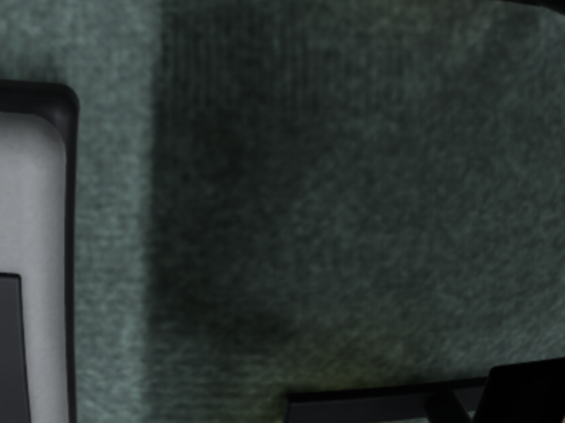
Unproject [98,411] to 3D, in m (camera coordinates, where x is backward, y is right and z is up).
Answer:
(-0.981, -0.269, -0.296)

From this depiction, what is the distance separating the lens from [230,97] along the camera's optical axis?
79.7 centimetres

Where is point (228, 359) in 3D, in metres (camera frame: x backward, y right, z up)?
(-0.980, -0.077, -0.209)

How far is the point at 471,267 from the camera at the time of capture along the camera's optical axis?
3.263ft

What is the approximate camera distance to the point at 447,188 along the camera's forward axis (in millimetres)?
919

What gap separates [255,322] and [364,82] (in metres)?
0.362

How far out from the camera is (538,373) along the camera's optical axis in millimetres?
354

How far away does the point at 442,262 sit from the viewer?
97.7cm

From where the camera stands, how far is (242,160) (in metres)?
0.838

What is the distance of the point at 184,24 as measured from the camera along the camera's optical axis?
0.746m

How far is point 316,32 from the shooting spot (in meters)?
0.781

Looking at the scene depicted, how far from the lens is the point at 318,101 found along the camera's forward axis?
82.2 cm

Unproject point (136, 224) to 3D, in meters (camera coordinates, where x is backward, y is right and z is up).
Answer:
(-0.851, -0.179, -0.018)
